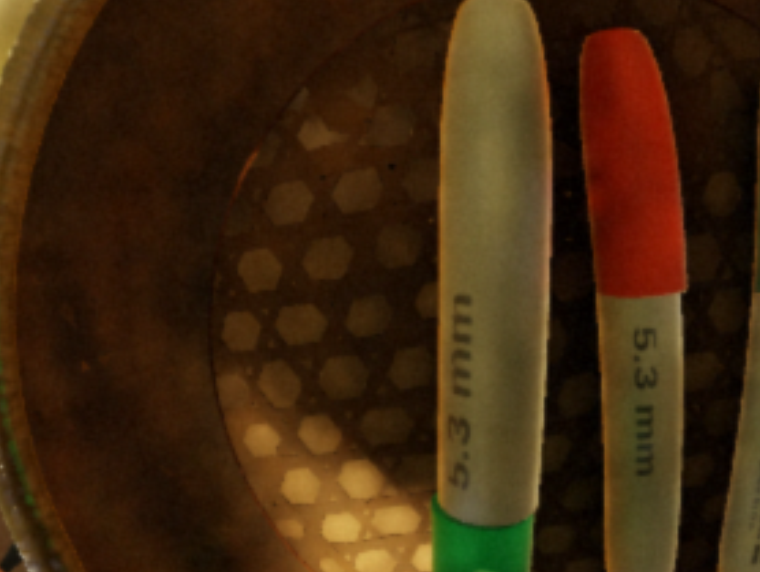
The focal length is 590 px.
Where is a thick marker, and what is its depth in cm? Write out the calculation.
Location: (479, 524)
Endpoints: (440, 353), (546, 355)
Apparent size = √((546 - 440)² + (355 - 353)²) = 106 px
Real size ≈ 1.6 cm
Distance = focal length · real size / apparent size = 590 · 1.6 / 106 = 8.9 cm
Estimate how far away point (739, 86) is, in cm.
11.5
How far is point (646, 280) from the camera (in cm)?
10.7
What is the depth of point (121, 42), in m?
0.082
